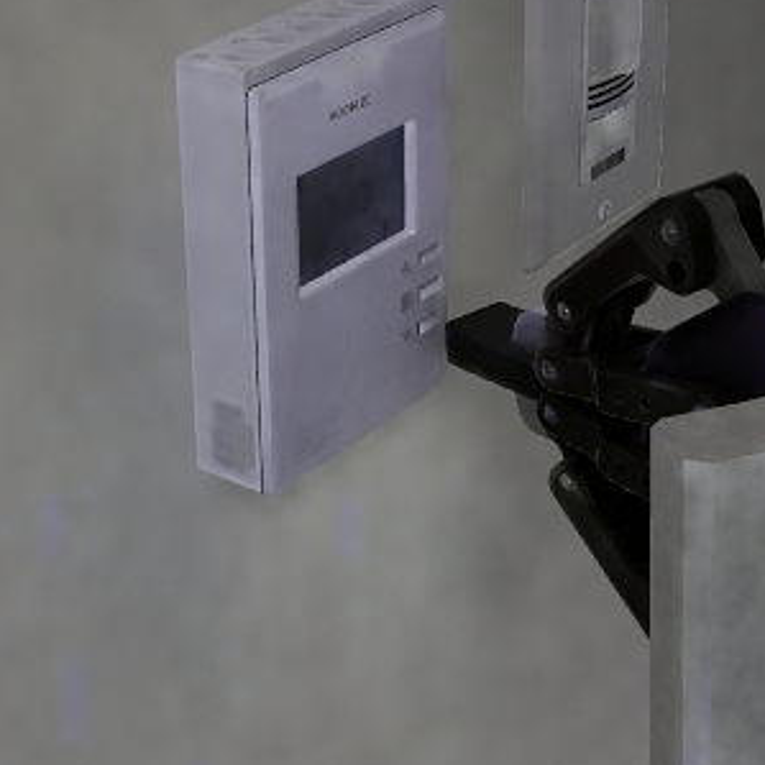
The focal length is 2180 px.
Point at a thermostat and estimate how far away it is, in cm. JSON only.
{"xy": [305, 326], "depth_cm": 55.0}
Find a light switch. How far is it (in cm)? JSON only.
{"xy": [576, 44], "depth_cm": 66.2}
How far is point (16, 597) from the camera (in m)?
0.53
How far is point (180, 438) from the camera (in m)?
0.56
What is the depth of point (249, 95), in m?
0.51
